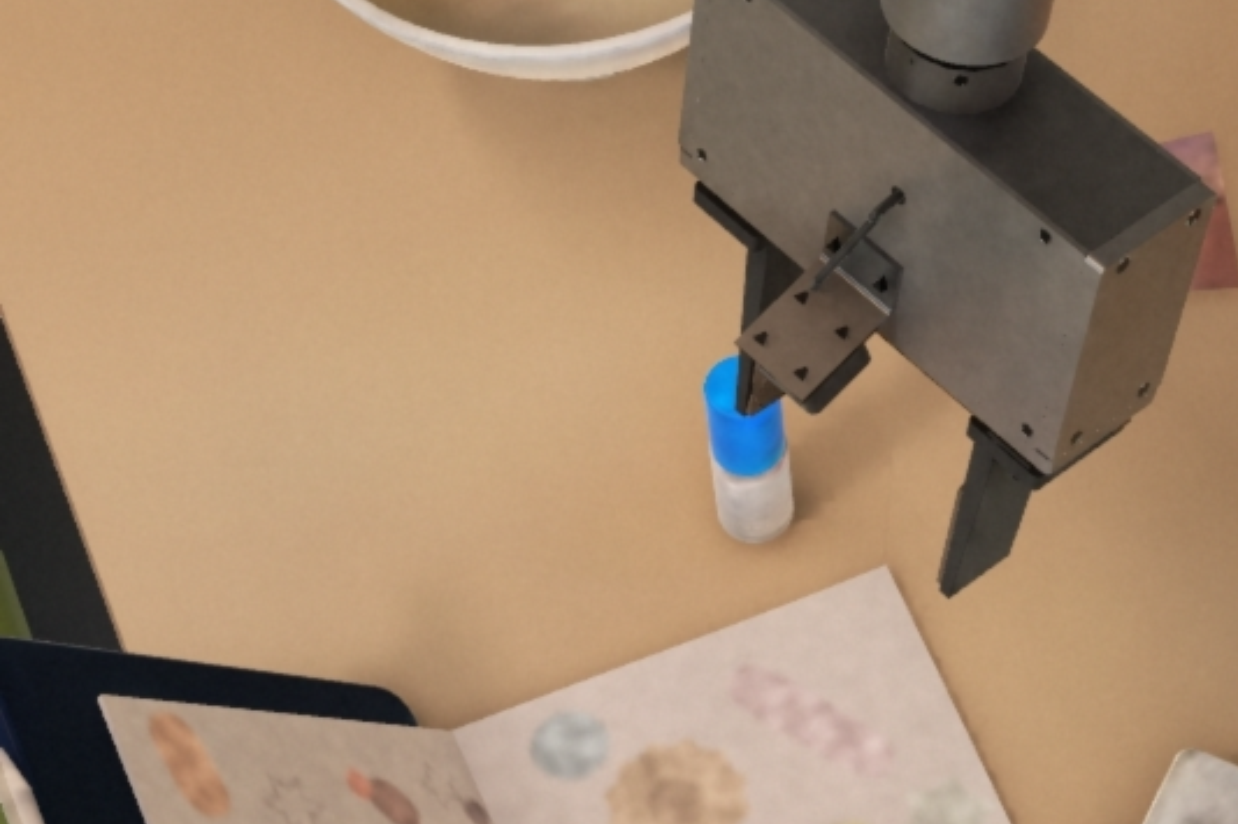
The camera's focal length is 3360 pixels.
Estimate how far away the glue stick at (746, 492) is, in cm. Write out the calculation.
True span ~ 2.5 cm
Endpoints: (715, 495), (791, 488)
Span in the image = sqrt((791 - 715)**2 + (495 - 488)**2) = 76 px
Depth = focal length * true span / span in the image = 3360 * 2.5 / 76 = 110.5 cm
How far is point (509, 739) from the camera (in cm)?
108.9
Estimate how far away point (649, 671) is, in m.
1.099
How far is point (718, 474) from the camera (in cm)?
109.4
